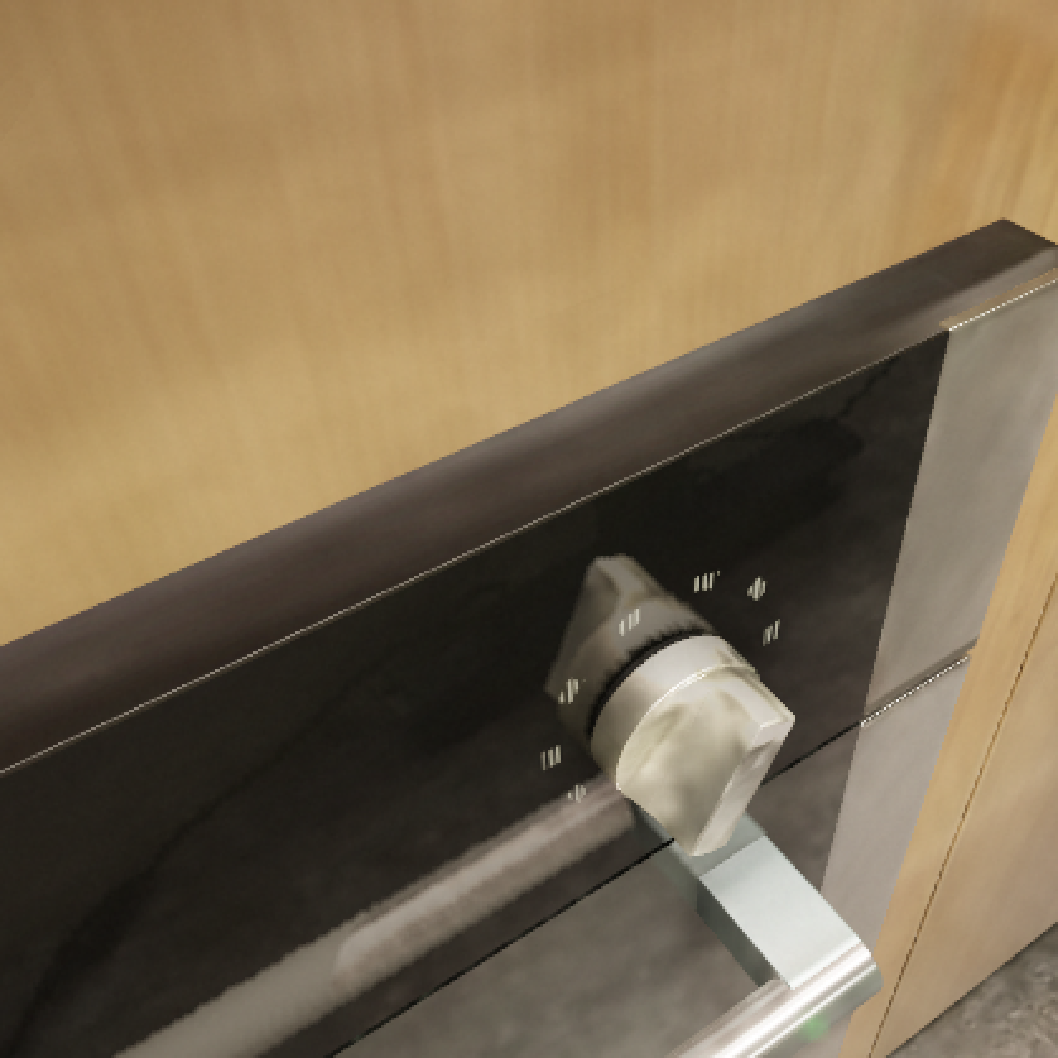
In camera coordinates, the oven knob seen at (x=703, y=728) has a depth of twenty-two centimetres.
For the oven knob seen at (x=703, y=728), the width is four centimetres.
